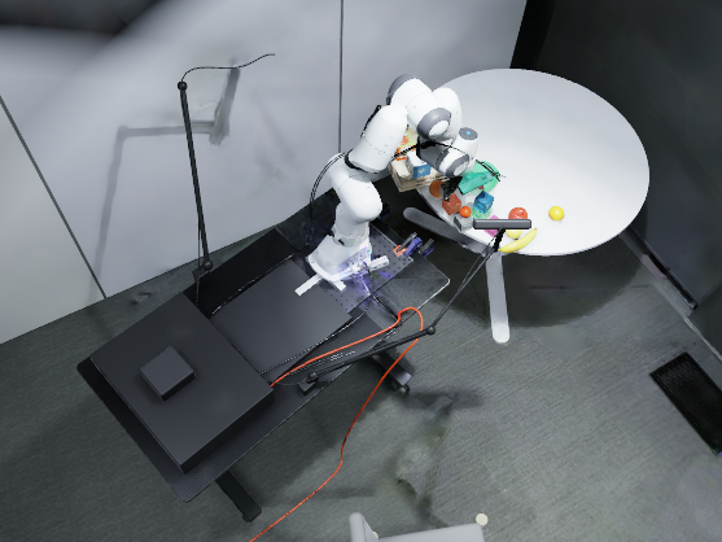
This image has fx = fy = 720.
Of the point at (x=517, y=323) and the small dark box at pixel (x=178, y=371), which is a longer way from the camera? The point at (x=517, y=323)
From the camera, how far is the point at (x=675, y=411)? 3.17m
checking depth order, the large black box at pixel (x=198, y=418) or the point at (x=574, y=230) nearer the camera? The large black box at pixel (x=198, y=418)
